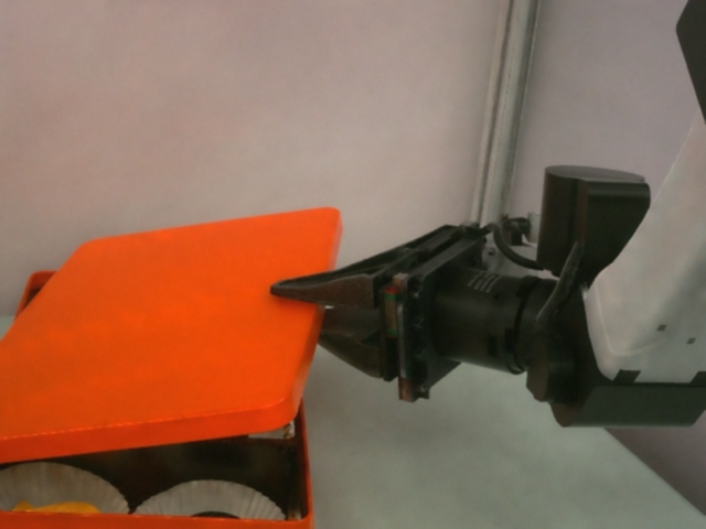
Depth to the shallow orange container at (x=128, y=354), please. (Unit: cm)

75.5

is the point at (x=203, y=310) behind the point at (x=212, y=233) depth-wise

No.

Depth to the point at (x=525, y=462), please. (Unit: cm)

90.4

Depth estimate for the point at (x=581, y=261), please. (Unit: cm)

69.2

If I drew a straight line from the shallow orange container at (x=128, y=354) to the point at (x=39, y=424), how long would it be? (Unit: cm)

8.4

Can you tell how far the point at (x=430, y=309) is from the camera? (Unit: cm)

76.1

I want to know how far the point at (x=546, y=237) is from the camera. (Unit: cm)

72.1

